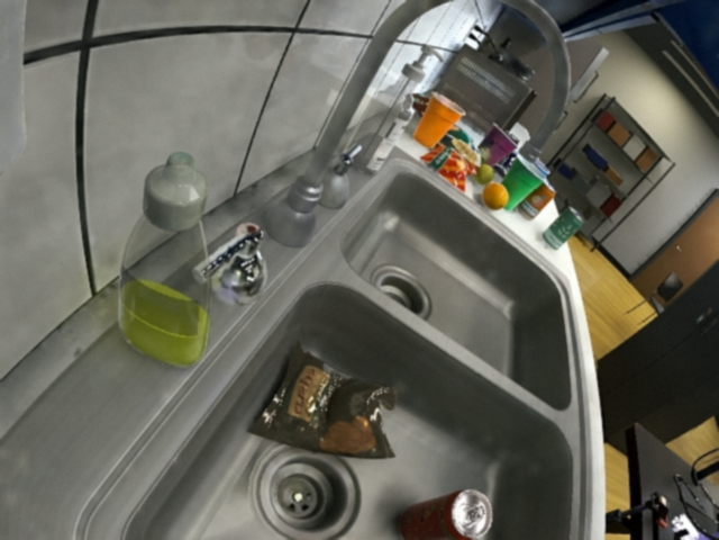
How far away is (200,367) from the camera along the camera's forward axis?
0.25 meters

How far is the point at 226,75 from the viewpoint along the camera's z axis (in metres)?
0.23

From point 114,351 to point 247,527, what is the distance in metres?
0.22

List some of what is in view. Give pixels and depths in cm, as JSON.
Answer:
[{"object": "clear pump bottle", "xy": [376, 126], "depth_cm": 50.8}, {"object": "brown snack bag", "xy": [333, 411], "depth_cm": 36.5}, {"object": "dish soap bottle", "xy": [174, 320], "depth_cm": 19.4}, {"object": "faucet spout", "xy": [349, 97], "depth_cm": 28.1}]

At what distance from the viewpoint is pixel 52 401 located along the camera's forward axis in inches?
6.67

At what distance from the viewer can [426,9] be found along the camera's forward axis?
22.7cm

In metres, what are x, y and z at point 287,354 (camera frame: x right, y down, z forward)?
(-0.089, 0.104, 0.423)

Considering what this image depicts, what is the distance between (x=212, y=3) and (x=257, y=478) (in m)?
0.41

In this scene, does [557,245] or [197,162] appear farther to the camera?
[557,245]

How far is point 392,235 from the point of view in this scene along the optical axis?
2.371ft

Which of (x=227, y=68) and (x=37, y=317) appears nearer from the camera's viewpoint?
(x=37, y=317)

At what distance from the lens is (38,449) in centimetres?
14.4

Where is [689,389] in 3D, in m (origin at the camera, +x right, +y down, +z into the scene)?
(1.861, 0.675, 1.328)

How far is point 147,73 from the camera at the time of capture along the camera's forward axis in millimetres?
160

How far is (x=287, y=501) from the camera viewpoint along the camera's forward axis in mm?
359

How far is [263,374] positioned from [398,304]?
0.570 feet

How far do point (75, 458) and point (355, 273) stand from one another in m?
0.33

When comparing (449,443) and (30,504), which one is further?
(449,443)
